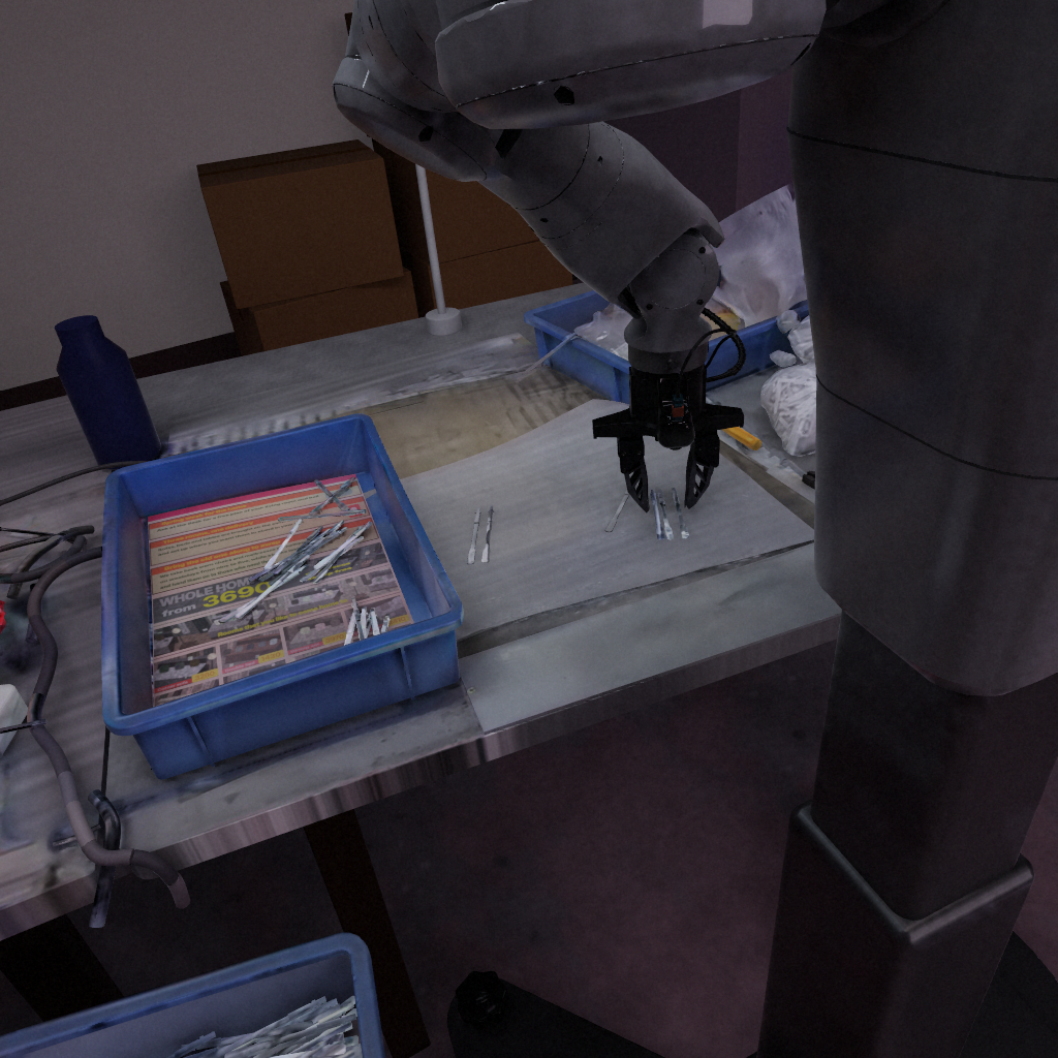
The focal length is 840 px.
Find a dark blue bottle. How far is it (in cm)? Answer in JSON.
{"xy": [96, 386], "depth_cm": 105.0}
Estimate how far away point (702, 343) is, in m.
0.77
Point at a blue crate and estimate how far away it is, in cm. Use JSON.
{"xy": [306, 708], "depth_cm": 68.5}
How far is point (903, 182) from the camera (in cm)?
29.6
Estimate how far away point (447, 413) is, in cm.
117.0
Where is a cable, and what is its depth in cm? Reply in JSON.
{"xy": [79, 813], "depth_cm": 61.9}
